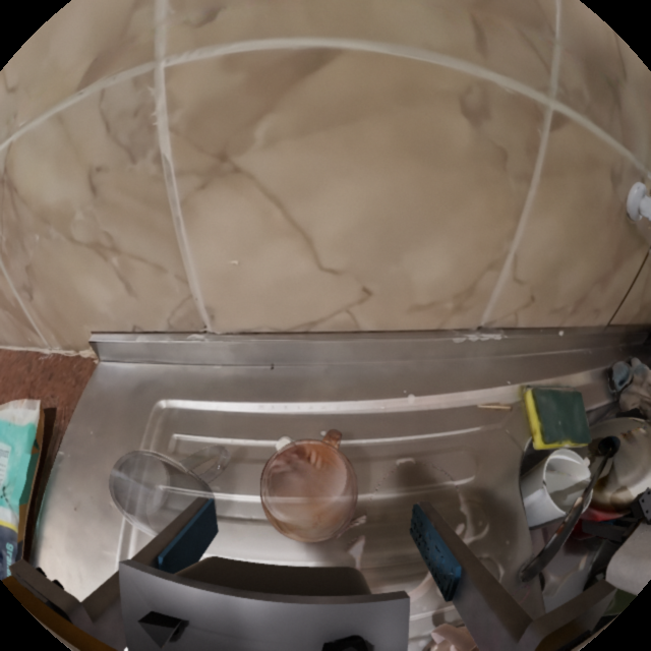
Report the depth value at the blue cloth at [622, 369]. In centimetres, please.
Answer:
31 cm.
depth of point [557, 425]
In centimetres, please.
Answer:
26 cm.
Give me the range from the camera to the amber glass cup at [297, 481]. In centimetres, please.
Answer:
17 cm.
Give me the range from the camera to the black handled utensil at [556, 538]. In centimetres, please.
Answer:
16 cm.
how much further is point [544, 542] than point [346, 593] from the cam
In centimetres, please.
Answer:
22 cm.
